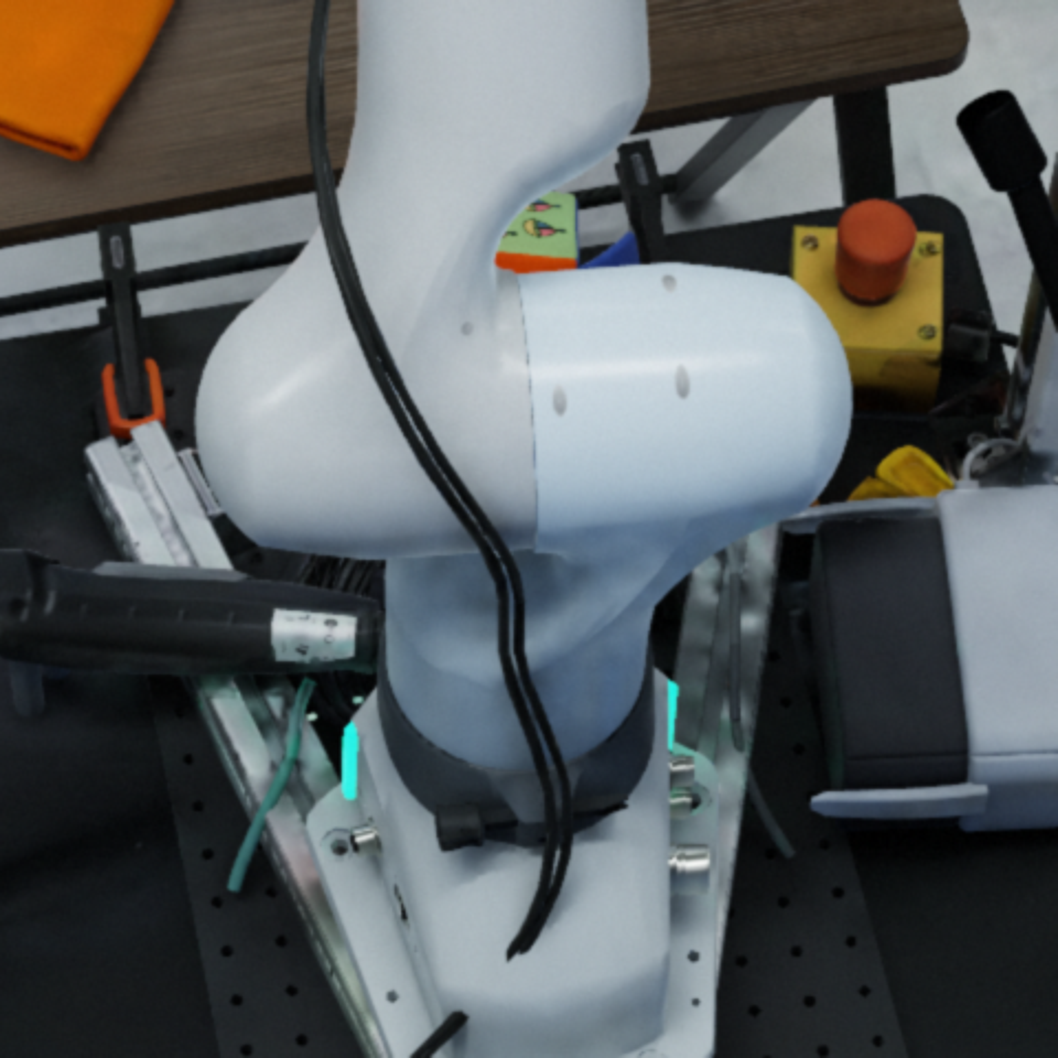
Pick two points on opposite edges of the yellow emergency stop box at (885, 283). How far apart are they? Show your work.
Real size: about 10.2 cm
Opposite edges: (848, 207), (936, 389)
Apparent size = sqrt((936 - 848)^2 + (389 - 207)^2) = 202 px
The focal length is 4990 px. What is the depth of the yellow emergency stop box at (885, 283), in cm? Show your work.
Distance = focal length * real size / apparent size = 4990 * 10.2 / 202 = 252.0 cm
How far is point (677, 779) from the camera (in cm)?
217.8
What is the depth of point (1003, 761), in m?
2.239
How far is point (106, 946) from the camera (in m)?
2.292
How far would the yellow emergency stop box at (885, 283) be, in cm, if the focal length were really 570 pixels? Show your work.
Distance = focal length * real size / apparent size = 570 * 10.2 / 202 = 28.8 cm
